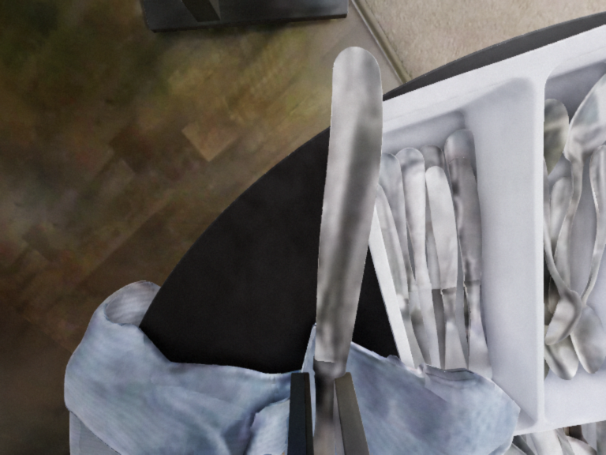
I'd like the distance from the camera to the spoon located at 591,110. I need it in millimetres. Leave out the unit.
Answer: 146
How far from the camera would you say the surface at 145,13 is? I need it in millimetres. Leave out the unit.
Answer: 719
Give me the depth of the surface at 370,354. I need it in millimetres. Leave out the unit.
Answer: 165
From this vantage point, how far off is the knife located at 354,65? I need it in millimetres. Leave out the unit.
Answer: 61
Which is farther out, the surface at 585,145 or the surface at 318,122?
Answer: surface at 318,122
